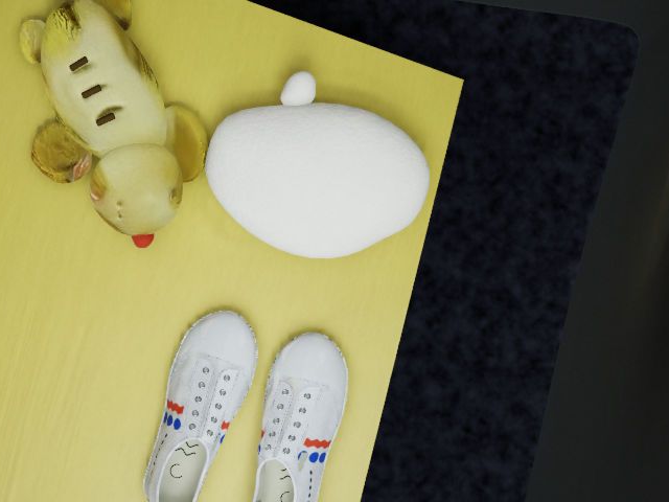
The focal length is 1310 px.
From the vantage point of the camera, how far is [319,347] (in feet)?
4.857

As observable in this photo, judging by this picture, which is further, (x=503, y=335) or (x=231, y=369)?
(x=503, y=335)

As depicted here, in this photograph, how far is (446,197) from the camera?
2279 mm

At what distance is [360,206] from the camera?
1.443m

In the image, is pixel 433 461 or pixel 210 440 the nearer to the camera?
pixel 210 440

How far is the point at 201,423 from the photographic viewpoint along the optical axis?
56.46 inches

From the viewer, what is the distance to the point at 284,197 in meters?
1.442

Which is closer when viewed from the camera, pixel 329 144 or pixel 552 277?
pixel 329 144

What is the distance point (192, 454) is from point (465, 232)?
912 mm

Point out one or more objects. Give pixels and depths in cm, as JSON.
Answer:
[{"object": "white shoe", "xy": [225, 371], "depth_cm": 146.3}, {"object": "yellow-brown animal toy", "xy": [113, 71], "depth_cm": 146.1}]

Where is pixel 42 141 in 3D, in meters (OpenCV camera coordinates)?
(-0.333, -0.125, 1.500)

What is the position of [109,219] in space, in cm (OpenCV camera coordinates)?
(-25.0, -3.5, 146.1)

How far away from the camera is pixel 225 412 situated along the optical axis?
1.451 m

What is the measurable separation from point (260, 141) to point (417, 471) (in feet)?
3.161

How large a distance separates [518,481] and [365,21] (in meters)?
0.839

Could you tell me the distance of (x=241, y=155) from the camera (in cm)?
144.8

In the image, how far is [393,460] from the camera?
224.2 centimetres

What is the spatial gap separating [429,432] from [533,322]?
261 millimetres
